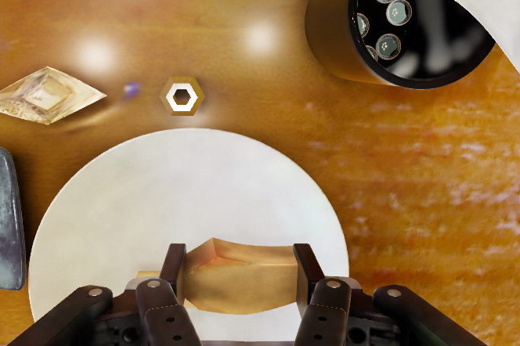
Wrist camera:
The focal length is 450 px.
Q1. Estimate depth: the hexagonal nut. Round it.
A1. It's roughly 29 cm from the lens.

Q2. Would the hand remain short of the angular faceted block at (63,98) following a 5 cm forward move along its axis?
A2. yes

Q3. Is the hexagonal nut further left than the gripper is?
A3. yes

Q4. Is the angular faceted block at (63,98) right of the gripper or left of it?
A4. Left!

